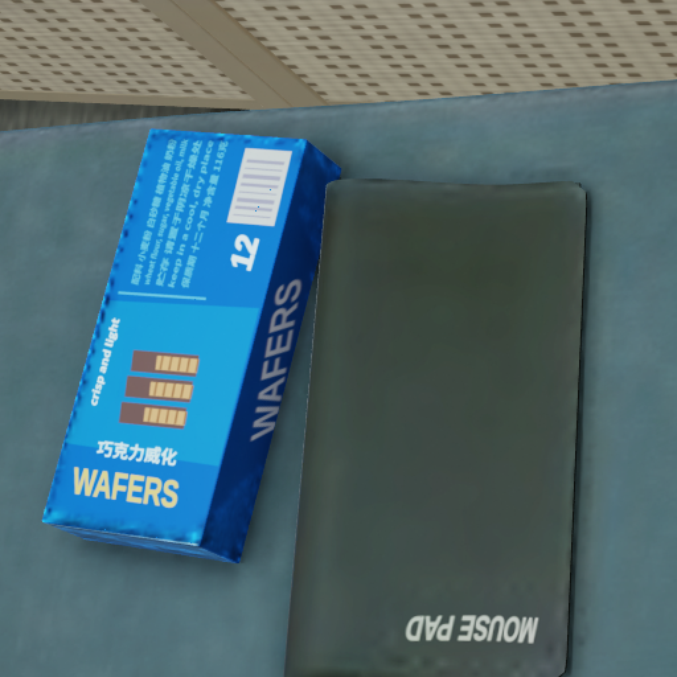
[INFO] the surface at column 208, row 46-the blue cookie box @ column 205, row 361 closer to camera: the blue cookie box @ column 205, row 361
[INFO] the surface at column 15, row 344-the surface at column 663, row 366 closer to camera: the surface at column 663, row 366
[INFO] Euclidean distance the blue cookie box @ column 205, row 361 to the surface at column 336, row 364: 66mm
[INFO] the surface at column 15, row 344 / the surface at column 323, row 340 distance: 206mm
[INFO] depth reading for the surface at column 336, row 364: 1048mm
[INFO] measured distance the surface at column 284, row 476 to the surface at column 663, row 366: 200mm
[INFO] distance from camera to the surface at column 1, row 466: 1152mm
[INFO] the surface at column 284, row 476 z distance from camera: 1069mm
